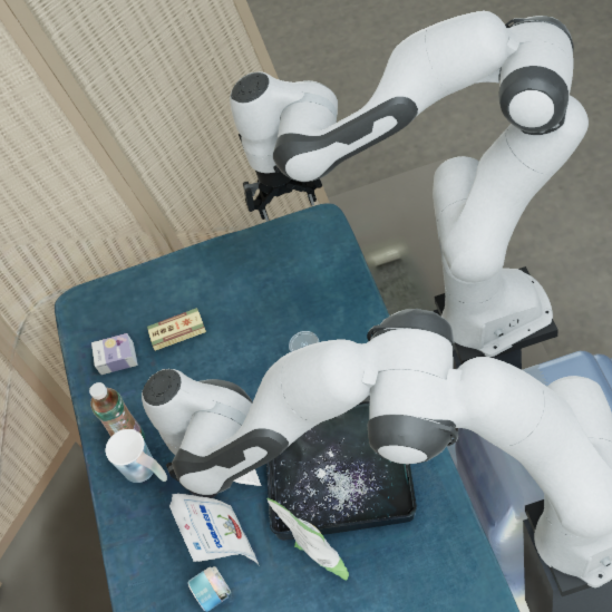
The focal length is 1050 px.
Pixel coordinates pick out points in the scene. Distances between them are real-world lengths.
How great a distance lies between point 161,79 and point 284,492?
0.986 m

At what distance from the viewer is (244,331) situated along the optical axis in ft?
7.449

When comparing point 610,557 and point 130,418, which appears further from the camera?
point 130,418

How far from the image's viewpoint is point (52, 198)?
7.838 feet

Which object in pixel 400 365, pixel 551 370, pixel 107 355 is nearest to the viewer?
pixel 400 365

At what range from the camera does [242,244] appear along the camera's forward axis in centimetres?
241.0

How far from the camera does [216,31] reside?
2.439 meters

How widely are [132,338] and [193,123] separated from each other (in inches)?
22.39

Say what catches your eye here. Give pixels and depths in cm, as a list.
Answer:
- brown tea bottle (122, 418): 205.1 cm
- corn starch bag (300, 530): 183.6 cm

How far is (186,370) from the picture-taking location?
7.349 ft

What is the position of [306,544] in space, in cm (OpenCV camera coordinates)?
(0.0, 42.2, 185.3)

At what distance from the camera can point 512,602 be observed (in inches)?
72.41

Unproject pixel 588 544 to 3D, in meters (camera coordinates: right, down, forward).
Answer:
(0.470, 0.397, 1.745)

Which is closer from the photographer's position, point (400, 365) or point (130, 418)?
point (400, 365)

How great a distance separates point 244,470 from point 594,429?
1.733 feet

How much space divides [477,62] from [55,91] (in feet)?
3.213

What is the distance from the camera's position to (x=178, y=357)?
7.426 ft

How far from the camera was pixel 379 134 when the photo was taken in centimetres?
168.9
